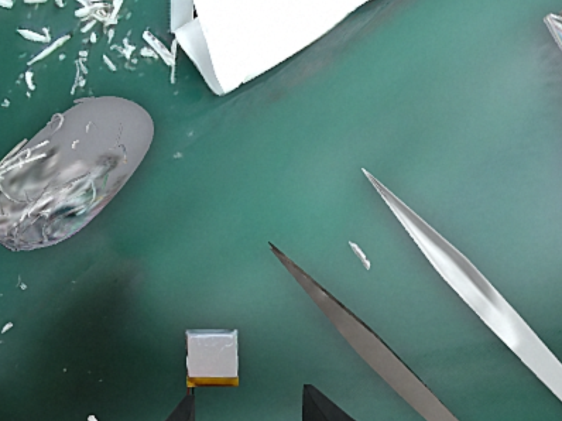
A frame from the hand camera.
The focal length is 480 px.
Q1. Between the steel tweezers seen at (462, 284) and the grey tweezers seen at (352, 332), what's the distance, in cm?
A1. Roughly 4.1 cm.

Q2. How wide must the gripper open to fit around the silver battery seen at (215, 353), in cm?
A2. Roughly 1.9 cm.

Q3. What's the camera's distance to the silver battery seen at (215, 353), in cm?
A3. Roughly 17.3 cm.

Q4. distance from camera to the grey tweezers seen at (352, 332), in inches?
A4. Roughly 6.7 in.

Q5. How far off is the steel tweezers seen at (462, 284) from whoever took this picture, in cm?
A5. Roughly 16.6 cm.

